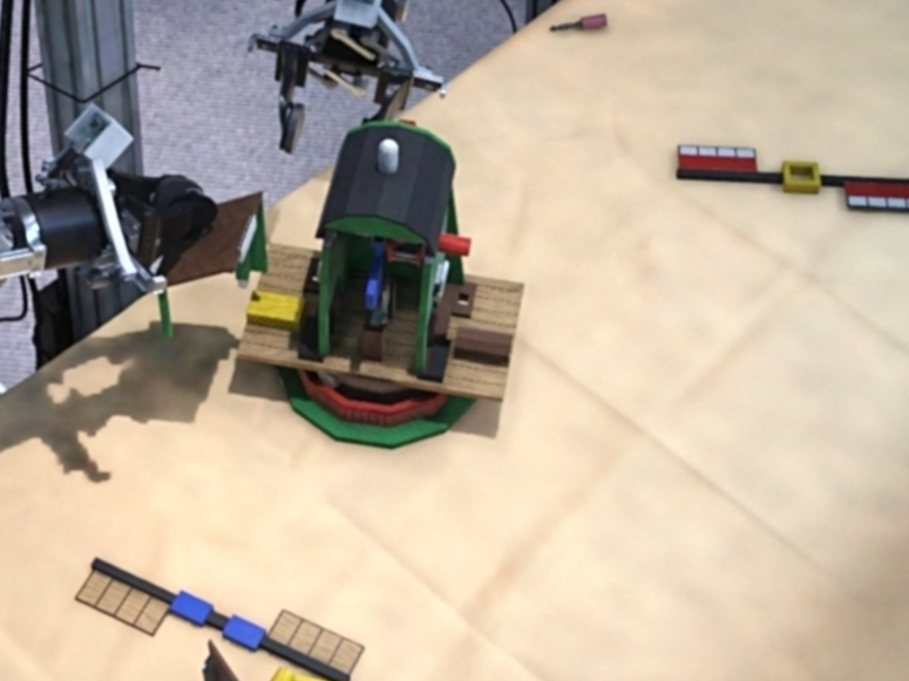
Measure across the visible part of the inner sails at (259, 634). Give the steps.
True span: about 22.0 cm
Endpoints: (82, 585), (357, 662)
Span in pixels = sqrt((357 - 82)^2 + (662 - 585)^2) = 286 px
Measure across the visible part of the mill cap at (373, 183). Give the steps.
True span: about 8.9 cm
Endpoints: (332, 174), (447, 200)
Span in pixels = sqrt((447 - 332)^2 + (200 - 174)^2) = 118 px
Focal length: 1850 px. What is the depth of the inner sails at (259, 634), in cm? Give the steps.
Distance from the camera = focal length * true span / span in pixels = 1850 * 22.0 / 286 = 142.3 cm
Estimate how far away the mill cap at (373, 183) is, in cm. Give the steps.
Distance from the camera = focal length * true span / span in pixels = 1850 * 8.9 / 118 = 139.5 cm
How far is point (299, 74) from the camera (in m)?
1.55
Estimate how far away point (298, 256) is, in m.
1.55
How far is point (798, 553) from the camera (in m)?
1.43
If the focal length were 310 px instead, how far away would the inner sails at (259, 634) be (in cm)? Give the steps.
Distance from the camera = focal length * true span / span in pixels = 310 * 22.0 / 286 = 23.8 cm
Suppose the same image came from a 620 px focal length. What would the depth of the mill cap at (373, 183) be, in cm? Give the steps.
Distance from the camera = focal length * true span / span in pixels = 620 * 8.9 / 118 = 46.8 cm
